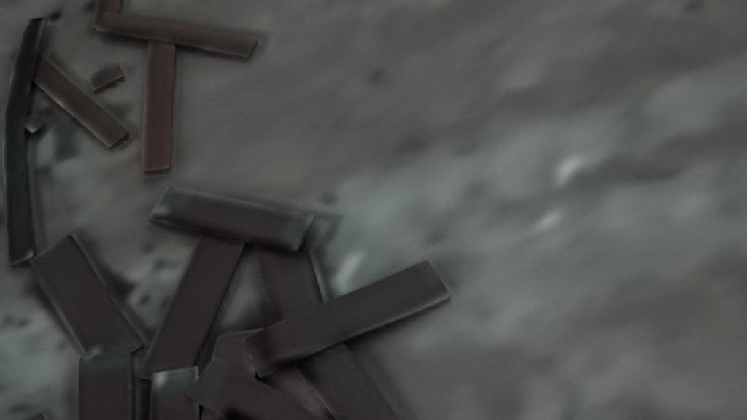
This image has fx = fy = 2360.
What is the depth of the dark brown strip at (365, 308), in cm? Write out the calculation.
Physical size ~ 7.1 cm
Edges: (250, 358), (439, 278)
Apparent size = sqrt((439 - 250)**2 + (358 - 278)**2) = 205 px
Distance from the camera = focal length * physical size / apparent size = 2360 * 7.1 / 205 = 81.7 cm
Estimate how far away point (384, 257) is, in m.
0.834
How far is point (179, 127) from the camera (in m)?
0.892
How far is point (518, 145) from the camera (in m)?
0.851
